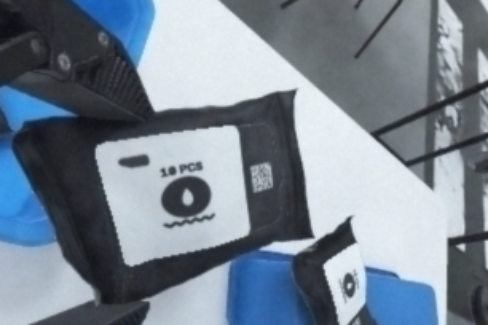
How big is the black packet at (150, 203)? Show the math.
True span ≈ 12.6 cm
Endpoints: (47, 215), (306, 185)
Span in the image = √((306 - 47)² + (215 - 185)²) = 261 px
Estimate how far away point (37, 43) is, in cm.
9.9
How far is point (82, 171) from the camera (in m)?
0.148
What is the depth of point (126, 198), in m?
0.155
